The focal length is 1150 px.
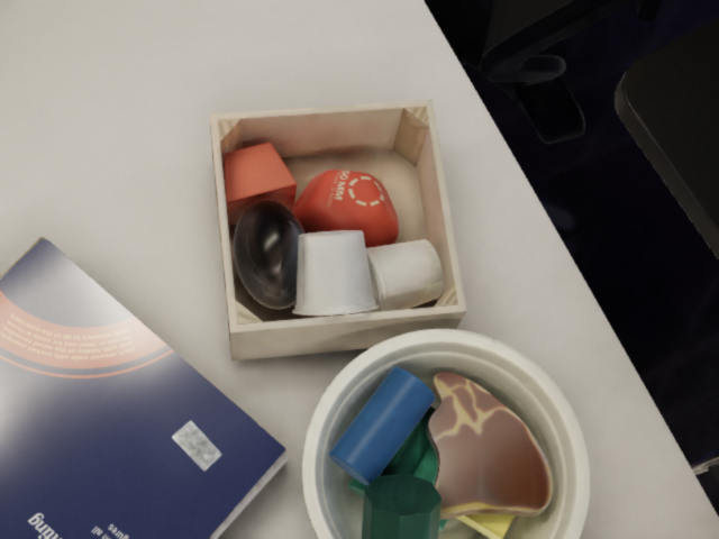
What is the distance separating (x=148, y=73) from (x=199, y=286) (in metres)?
0.15

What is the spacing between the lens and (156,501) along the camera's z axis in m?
0.60

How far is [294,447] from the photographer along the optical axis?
0.66 metres

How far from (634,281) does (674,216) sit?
4.54 inches

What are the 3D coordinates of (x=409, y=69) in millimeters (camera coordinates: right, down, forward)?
(33, -131, 752)

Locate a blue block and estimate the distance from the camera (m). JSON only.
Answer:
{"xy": [381, 429], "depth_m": 0.610}

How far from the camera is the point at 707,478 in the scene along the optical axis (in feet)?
4.77

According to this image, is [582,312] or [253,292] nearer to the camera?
[253,292]

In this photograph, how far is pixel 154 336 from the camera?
2.071 feet

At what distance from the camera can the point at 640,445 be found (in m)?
0.68

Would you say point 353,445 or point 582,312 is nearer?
point 353,445

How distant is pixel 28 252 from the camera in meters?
0.64

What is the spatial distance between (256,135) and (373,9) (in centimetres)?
14.2

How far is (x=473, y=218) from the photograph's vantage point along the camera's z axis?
0.72 meters

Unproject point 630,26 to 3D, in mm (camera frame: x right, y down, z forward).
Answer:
(392, -352, 1661)

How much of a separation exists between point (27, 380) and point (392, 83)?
299 mm

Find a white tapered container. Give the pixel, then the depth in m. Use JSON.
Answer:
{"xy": [320, 290], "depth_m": 0.628}

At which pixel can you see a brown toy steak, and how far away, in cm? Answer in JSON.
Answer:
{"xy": [465, 450], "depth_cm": 62.4}

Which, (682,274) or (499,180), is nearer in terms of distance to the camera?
(499,180)

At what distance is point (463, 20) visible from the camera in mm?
1179
